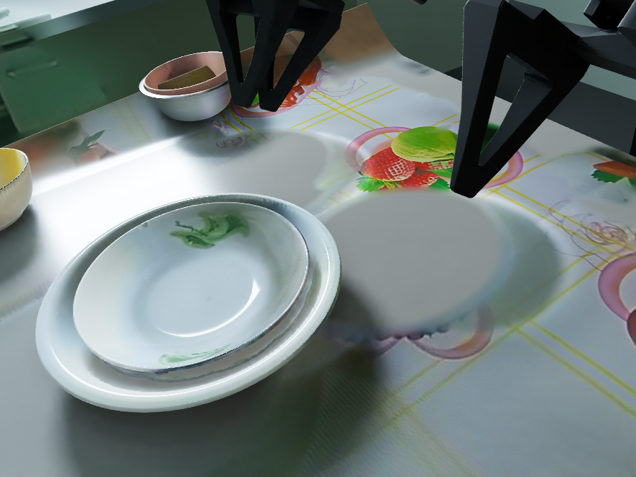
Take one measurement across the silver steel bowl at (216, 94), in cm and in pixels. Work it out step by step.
Real size ≈ 9.0 cm
Edge pixels: (151, 97), (229, 101)
Size in pixels = √((229 - 151)² + (101 - 97)²) = 78 px
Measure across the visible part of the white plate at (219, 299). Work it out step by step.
Real size ≈ 16.2 cm
Edge pixels: (74, 326), (308, 248)
Size in pixels = √((308 - 74)² + (326 - 248)²) = 247 px
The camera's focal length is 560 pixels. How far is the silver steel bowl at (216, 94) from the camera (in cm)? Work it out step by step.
Depth = focal length · real size / size in pixels = 560 · 9.0 / 78 = 64.6 cm
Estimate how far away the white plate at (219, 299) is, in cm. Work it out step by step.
Depth = focal length · real size / size in pixels = 560 · 16.2 / 247 = 36.7 cm
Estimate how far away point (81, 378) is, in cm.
33.1
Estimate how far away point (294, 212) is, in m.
0.44
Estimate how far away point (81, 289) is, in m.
0.39
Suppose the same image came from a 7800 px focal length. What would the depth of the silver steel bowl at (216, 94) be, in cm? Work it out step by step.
Depth = focal length · real size / size in pixels = 7800 · 9.0 / 78 = 900.0 cm
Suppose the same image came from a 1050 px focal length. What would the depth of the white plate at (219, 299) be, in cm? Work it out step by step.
Depth = focal length · real size / size in pixels = 1050 · 16.2 / 247 = 68.9 cm
